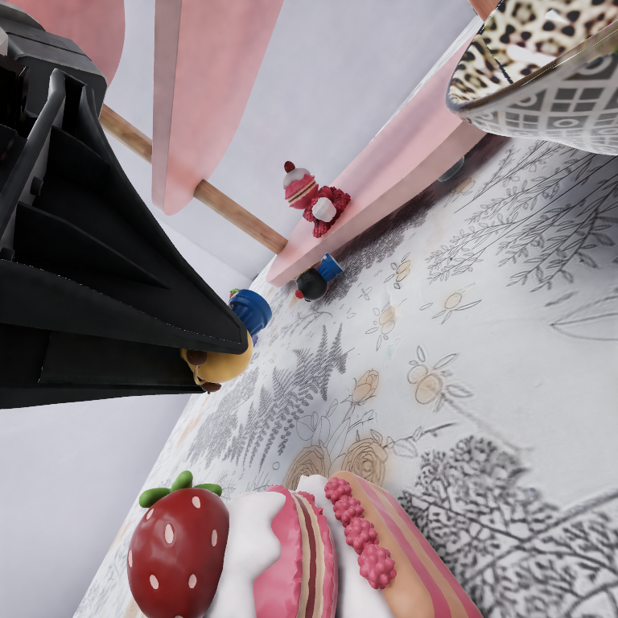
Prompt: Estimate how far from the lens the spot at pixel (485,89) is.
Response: 10.6 cm

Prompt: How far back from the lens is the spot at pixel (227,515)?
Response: 6.9 cm

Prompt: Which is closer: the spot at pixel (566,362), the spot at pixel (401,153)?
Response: the spot at pixel (566,362)

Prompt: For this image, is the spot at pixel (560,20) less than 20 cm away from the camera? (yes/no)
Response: yes

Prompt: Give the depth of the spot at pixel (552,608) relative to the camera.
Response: 6.0 cm

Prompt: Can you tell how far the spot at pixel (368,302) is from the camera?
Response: 20.1 cm

